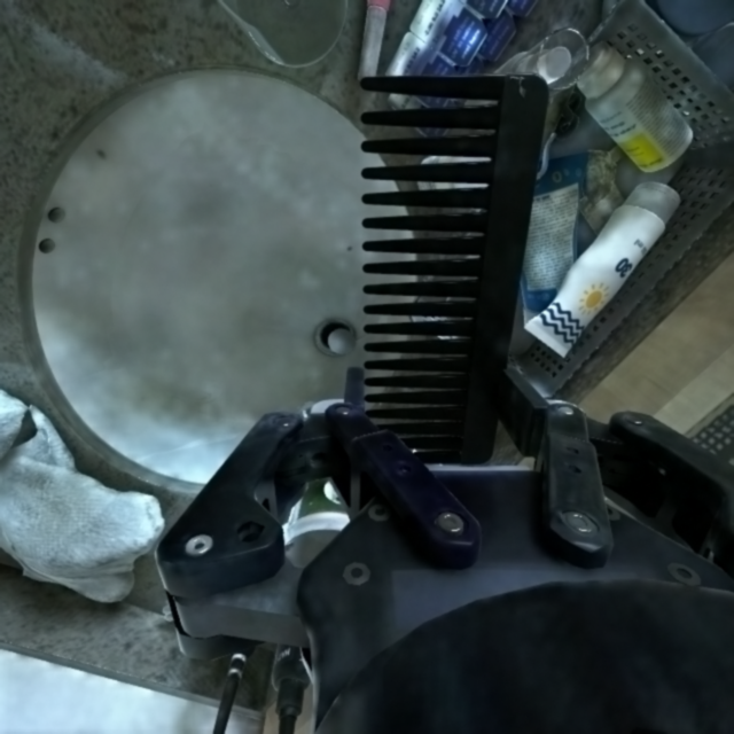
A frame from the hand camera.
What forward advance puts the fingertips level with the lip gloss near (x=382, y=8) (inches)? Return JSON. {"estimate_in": 6.5}
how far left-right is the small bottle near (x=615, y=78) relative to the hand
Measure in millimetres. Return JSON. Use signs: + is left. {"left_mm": -130}
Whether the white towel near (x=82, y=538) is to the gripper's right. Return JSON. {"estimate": false}
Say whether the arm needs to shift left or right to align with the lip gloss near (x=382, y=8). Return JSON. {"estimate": "left"}
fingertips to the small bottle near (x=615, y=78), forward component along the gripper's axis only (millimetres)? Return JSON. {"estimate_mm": 138}
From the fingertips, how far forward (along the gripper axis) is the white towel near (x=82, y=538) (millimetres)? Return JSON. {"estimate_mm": 139}
